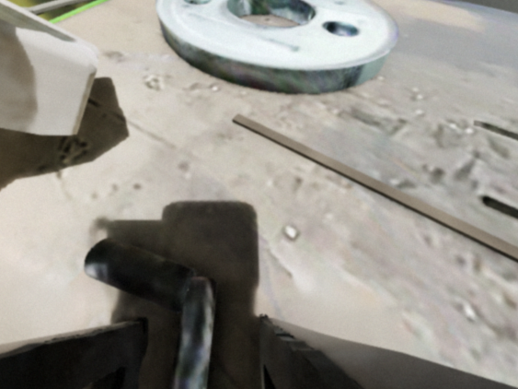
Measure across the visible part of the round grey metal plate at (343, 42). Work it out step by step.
True span: about 16.6 cm
Opposite edges: (165, 41), (396, 41)
Span in the image = 396 - 165 = 231 px
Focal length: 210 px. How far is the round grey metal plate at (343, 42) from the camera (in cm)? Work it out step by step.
Depth = focal length * true span / span in the image = 210 * 16.6 / 231 = 15.1 cm
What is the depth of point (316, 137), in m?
0.13
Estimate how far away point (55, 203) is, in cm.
10.4
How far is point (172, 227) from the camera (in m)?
0.10
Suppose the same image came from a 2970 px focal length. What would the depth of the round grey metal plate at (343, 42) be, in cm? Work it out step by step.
Depth = focal length * true span / span in the image = 2970 * 16.6 / 231 = 213.4 cm
